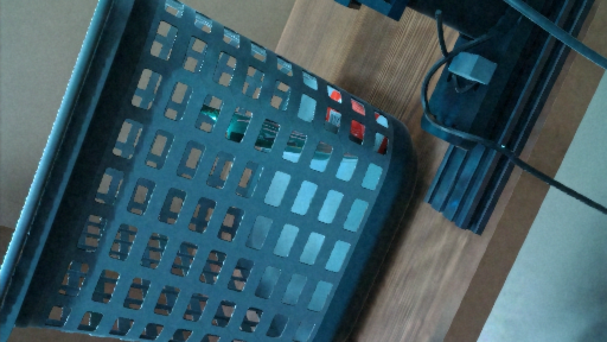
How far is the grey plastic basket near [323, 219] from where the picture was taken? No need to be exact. Around 26in
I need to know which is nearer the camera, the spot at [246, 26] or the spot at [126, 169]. The spot at [126, 169]
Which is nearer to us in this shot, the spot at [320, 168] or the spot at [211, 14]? The spot at [320, 168]
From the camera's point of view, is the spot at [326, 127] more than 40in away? Nope
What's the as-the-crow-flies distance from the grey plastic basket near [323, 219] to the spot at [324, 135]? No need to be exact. Around 7in
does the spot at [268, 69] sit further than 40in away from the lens Nope
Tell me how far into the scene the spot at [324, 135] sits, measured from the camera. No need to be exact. Around 20in
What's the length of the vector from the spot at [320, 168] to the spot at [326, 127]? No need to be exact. Around 2in
